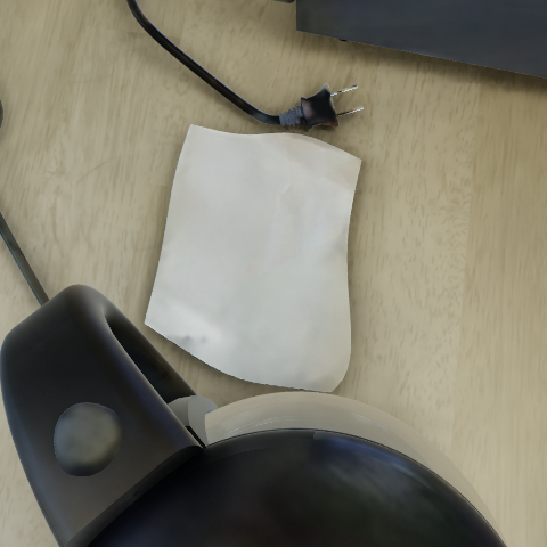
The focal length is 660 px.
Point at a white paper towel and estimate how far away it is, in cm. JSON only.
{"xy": [277, 296], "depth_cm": 36.0}
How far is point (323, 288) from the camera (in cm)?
36.6
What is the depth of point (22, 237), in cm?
38.7
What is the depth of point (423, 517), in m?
0.144
